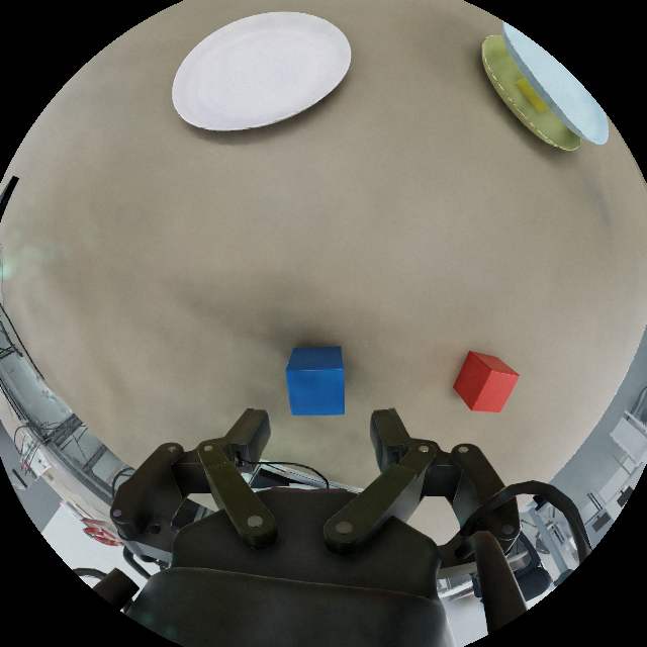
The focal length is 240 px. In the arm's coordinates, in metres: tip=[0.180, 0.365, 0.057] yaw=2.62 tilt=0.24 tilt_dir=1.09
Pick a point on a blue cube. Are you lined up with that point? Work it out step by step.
Blue cube: pixel (308, 365)
Spot straight below the gripper: (321, 389)
Offset right in the picture ≈ -0.010 m
Offset up in the picture ≈ 0.020 m
Picture right, in the arm's axes = (cos(yaw), sin(yaw)) = (cos(2.62), sin(2.62)) = (-0.867, 0.498)
Picture up, in the arm's axes = (-sin(yaw), cos(yaw)) = (-0.498, -0.867)
Move = offset right * picture right + offset up * picture up = -0.010 * (-0.867, 0.498) + 0.020 * (-0.498, -0.867) = (-0.001, -0.022) m
Target = tip + move = (0.180, 0.365) + (-0.001, -0.022) = (0.179, 0.343) m
Distance to move = sqrt((-0.001)^2 + (-0.022)^2) = 0.022 m
Lined up (within 0.02 m)? 0.022 >= 0.02, so no
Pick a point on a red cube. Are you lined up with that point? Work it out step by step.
Red cube: pixel (488, 393)
Spot straight below the gripper: (321, 389)
Offset right in the picture ≈ 0.170 m
Offset up in the picture ≈ -0.022 m
Picture right, in the arm's axes = (cos(yaw), sin(yaw)) = (cos(2.62), sin(2.62)) = (-0.867, 0.498)
Picture up, in the arm's axes = (-sin(yaw), cos(yaw)) = (-0.498, -0.867)
Move = offset right * picture right + offset up * picture up = 0.170 * (-0.867, 0.498) + (-0.022) * (-0.498, -0.867) = (-0.136, 0.104) m
Target = tip + move = (0.180, 0.365) + (-0.136, 0.104) = (0.044, 0.469) m
Distance to move = sqrt((-0.136)^2 + 0.104^2) = 0.171 m
Lined up (within 0.02 m)? 0.171 >= 0.02, so no
